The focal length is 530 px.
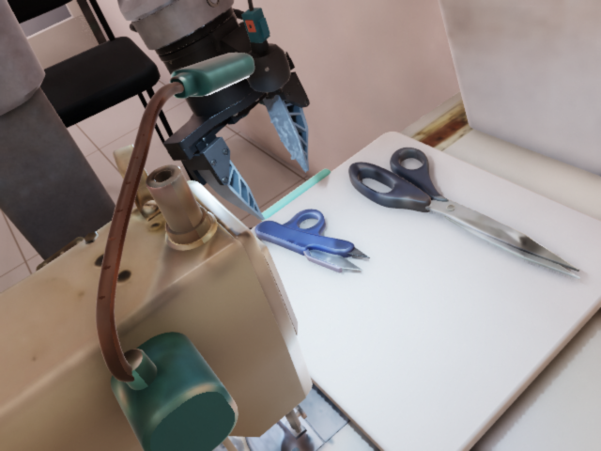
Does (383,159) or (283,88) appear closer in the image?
(283,88)

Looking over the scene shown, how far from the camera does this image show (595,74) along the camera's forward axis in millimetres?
439

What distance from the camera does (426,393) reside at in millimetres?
380

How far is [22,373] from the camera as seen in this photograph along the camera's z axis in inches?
8.15

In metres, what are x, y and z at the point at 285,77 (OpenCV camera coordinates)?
(-0.011, -0.108, 0.383)

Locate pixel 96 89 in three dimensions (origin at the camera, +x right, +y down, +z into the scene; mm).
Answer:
(-623, -414, 1607)

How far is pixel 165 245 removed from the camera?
23.9cm

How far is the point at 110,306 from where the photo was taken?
0.186 m

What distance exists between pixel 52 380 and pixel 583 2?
44.0 centimetres

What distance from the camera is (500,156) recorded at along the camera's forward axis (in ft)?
1.833

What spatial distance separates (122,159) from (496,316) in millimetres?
301

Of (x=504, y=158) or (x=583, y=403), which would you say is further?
(x=504, y=158)

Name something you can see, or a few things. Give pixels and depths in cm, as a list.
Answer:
- green gooseneck lamp (190, 401): 20.2 cm
- hollow cylinder (161, 189): 21.5 cm
- blue thread snips (305, 242): 50.0 cm
- black chair (95, 74): 169.1 cm
- large scissors (422, 195): 50.4 cm

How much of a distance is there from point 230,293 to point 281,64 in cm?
20.1

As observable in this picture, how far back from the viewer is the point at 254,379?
11.20 inches

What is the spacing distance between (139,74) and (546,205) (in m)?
1.413

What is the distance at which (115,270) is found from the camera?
7.54 inches

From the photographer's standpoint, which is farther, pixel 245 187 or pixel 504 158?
pixel 504 158
